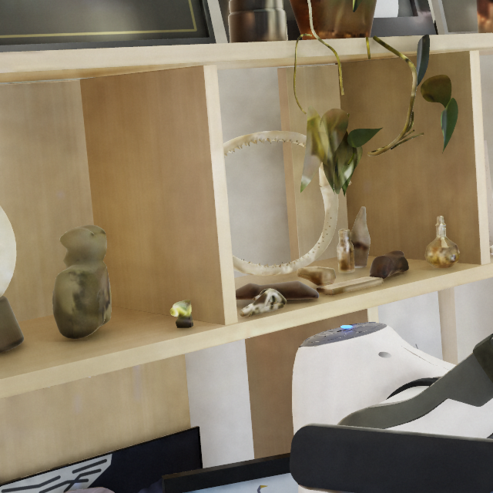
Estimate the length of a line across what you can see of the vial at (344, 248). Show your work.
Physical size ≈ 5.4 cm
Edge pixels: (344, 228), (346, 273)
Size in the image = √((346 − 344)² + (273 − 228)²) = 45 px
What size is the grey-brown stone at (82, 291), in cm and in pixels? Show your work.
Physical size ≈ 11.0 cm
Edge pixels: (82, 225), (82, 338)
Size in the image = 338 − 225 = 113 px
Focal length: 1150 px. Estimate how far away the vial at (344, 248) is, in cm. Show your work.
Distance = focal length × physical size ÷ size in the image = 1150 × 5.4 ÷ 45 = 138.0 cm
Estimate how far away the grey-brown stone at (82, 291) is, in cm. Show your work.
Distance = focal length × physical size ÷ size in the image = 1150 × 11.0 ÷ 113 = 111.9 cm
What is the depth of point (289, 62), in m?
1.311
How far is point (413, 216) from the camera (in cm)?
145.4
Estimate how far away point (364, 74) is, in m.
1.484
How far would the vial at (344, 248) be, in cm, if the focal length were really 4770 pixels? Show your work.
Distance = focal length × physical size ÷ size in the image = 4770 × 5.4 ÷ 45 = 572.4 cm
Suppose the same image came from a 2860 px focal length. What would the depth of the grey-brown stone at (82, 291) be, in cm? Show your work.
Distance = focal length × physical size ÷ size in the image = 2860 × 11.0 ÷ 113 = 278.4 cm
